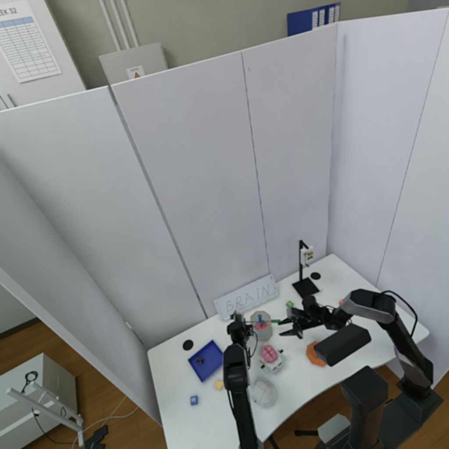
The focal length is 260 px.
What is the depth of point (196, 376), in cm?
117.6
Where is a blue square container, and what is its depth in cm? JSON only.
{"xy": [216, 358], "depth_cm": 122.2}
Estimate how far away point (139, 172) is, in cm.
87.4
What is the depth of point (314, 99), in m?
1.034
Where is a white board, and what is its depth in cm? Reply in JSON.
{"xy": [245, 293], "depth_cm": 138.5}
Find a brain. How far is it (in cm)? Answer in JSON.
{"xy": [267, 353], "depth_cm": 110.6}
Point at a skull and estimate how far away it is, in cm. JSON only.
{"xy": [274, 365], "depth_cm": 109.1}
